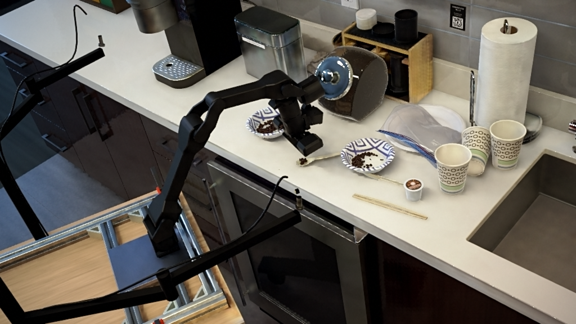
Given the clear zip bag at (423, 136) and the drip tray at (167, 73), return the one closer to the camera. clear zip bag
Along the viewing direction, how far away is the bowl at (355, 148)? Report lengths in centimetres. 176
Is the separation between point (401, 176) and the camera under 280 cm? yep
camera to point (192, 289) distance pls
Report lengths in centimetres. 160
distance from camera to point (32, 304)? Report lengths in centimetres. 164
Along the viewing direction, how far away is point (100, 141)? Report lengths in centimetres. 271
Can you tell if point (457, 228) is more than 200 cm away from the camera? nope
